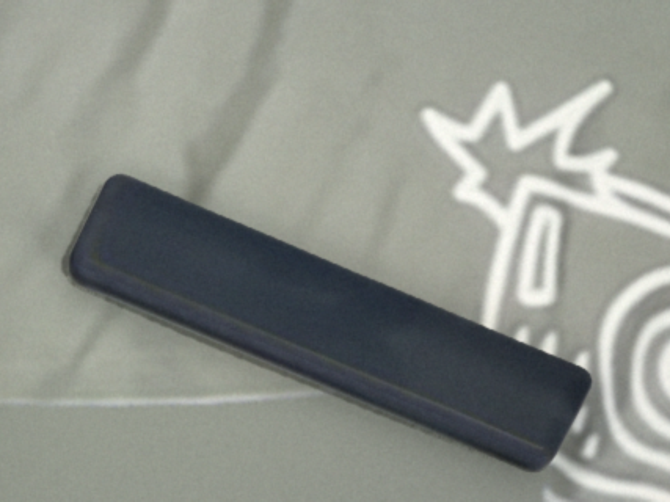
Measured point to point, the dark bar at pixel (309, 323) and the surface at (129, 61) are 10.9 cm apart.
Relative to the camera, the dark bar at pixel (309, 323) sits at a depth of 74.2 cm.
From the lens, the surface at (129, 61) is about 77.8 cm away.
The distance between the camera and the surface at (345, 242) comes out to 77.3 cm.
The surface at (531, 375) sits 74.7 cm from the camera.
